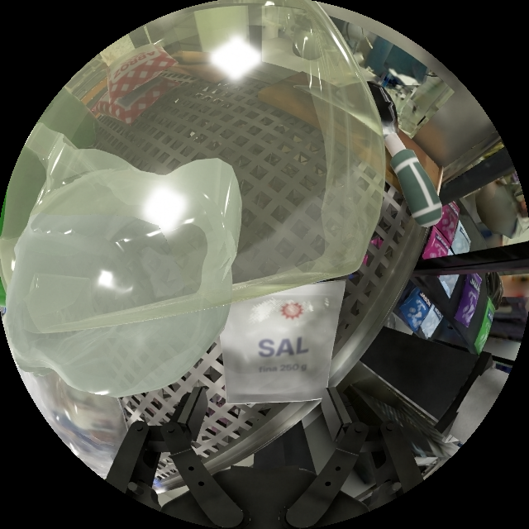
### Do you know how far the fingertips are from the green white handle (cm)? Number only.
23.3

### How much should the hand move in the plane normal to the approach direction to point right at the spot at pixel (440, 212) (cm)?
right by 16.3, up by 14.3

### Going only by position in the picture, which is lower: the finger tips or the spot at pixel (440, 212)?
the finger tips

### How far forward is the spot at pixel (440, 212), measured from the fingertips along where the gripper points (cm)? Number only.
1.2

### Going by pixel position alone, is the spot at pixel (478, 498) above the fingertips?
no

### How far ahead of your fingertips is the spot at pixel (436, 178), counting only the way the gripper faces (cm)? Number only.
6.1

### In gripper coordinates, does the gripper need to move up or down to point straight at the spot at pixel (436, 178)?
up

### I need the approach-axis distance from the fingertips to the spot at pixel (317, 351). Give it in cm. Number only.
0.8

